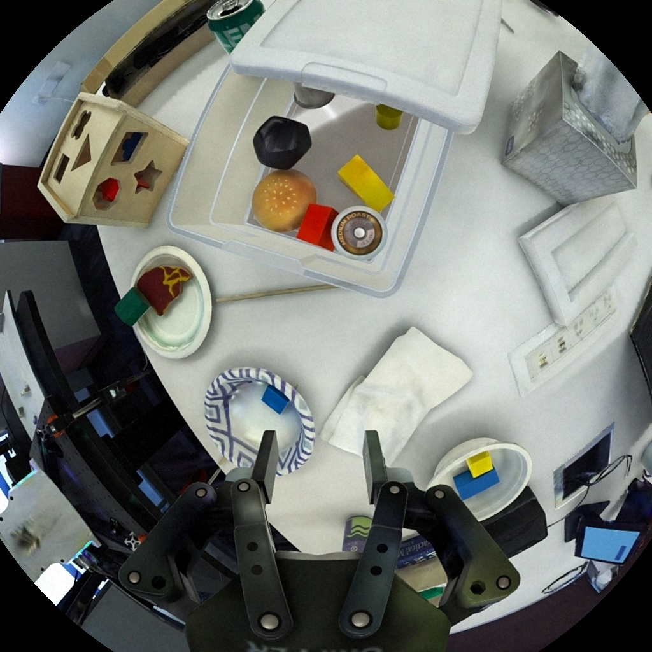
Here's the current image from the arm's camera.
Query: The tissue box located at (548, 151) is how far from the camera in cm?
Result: 15.6
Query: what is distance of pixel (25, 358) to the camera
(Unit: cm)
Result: 21.7
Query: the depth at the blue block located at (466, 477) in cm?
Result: 29.8
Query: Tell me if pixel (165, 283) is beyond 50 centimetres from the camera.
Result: Nope
